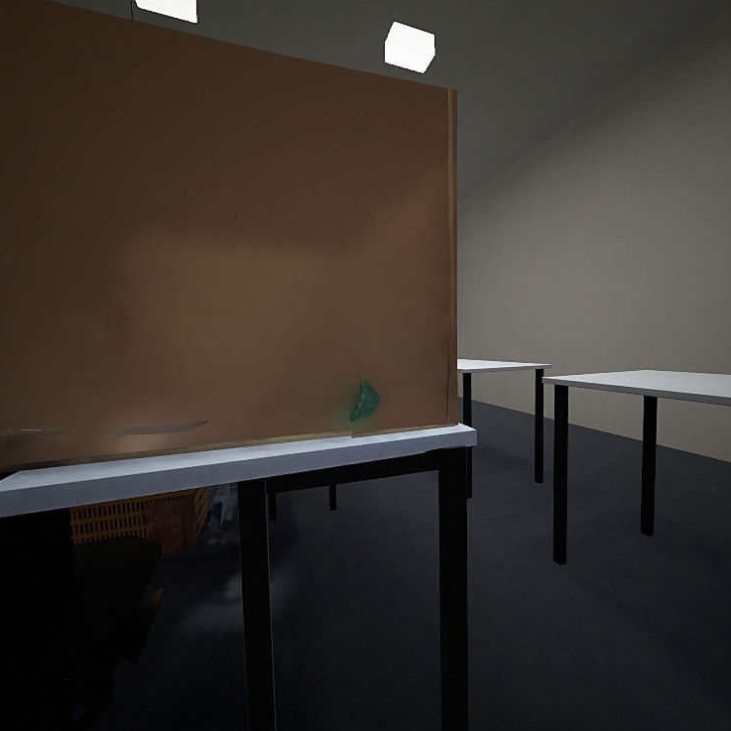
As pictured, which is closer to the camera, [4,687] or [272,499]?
[4,687]

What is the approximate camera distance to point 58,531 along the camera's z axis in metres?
0.825

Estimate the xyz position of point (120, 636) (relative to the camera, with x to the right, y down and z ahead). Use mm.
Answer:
(-629, 703, 848)

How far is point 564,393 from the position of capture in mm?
1227

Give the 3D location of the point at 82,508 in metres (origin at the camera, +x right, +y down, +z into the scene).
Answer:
(-1.133, 0.583, 1.325)

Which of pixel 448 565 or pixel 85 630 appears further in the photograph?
pixel 85 630

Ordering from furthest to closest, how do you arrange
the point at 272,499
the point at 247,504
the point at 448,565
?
1. the point at 272,499
2. the point at 448,565
3. the point at 247,504

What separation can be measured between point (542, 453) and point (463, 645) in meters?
1.726

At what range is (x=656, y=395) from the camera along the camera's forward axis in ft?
2.966

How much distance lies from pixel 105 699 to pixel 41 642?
21.8 cm

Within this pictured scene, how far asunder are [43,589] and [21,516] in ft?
0.607

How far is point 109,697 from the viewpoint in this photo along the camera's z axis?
0.771 meters

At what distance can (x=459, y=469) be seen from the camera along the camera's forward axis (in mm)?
517

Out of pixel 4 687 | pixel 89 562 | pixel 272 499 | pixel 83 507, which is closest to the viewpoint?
pixel 4 687

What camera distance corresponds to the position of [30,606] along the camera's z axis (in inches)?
29.76

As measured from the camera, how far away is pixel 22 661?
66.0 cm

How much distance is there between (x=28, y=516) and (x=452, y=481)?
94.3 centimetres

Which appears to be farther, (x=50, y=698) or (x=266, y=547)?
(x=50, y=698)

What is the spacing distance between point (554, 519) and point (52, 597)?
1.580 meters

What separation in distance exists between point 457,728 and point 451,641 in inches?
6.15

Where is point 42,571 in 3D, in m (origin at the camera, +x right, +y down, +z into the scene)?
(-0.748, 0.483, 0.766)

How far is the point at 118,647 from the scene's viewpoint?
0.817 m

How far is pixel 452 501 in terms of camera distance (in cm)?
51.6
